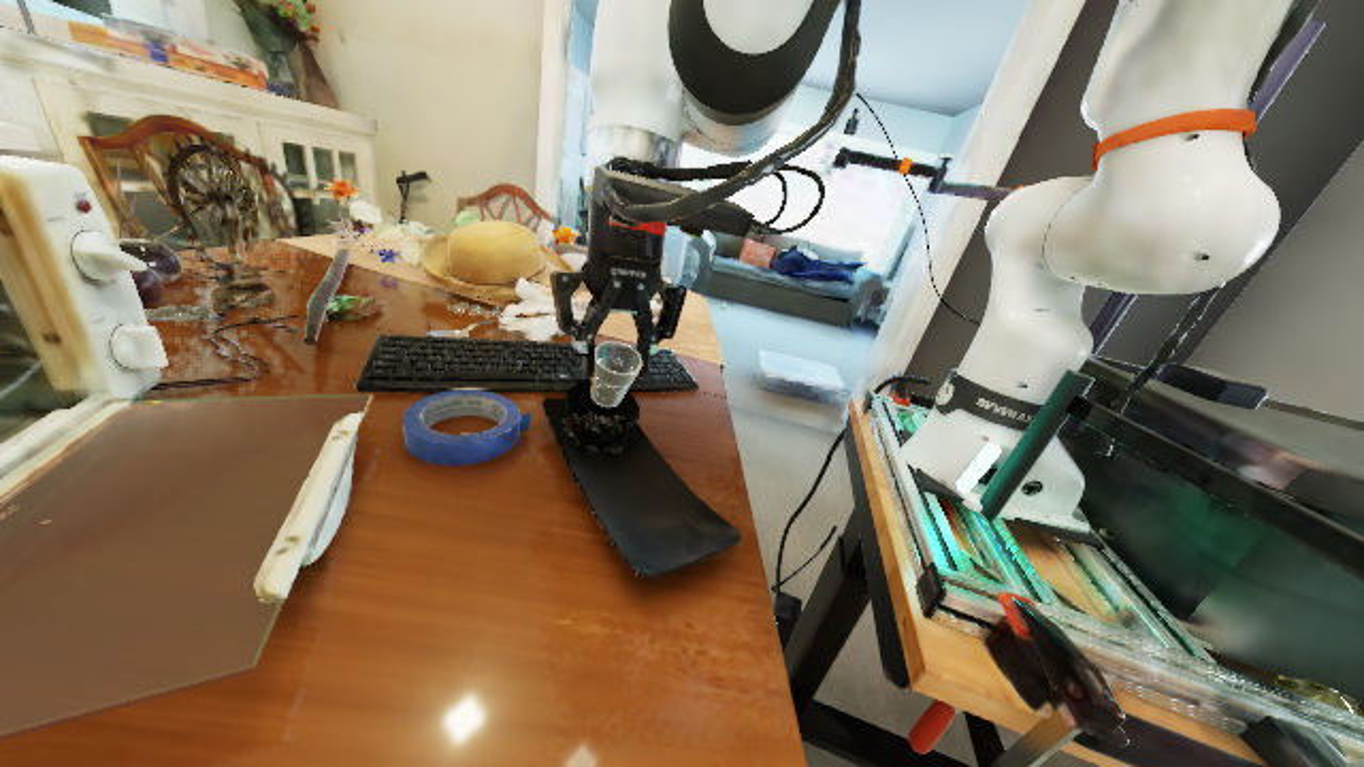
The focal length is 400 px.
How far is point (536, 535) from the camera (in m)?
0.33
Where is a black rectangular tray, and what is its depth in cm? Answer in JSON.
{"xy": [646, 506], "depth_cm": 37.7}
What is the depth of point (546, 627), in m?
0.27
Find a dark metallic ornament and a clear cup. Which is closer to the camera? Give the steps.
Dark metallic ornament: pixel (235, 288), depth ≈ 56.9 cm
Clear cup: pixel (612, 354), depth ≈ 44.4 cm
Compare the depths: 44.4 < 56.9
Closer: clear cup
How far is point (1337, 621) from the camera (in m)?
0.36
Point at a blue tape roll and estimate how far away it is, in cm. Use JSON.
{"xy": [506, 431], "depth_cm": 40.5}
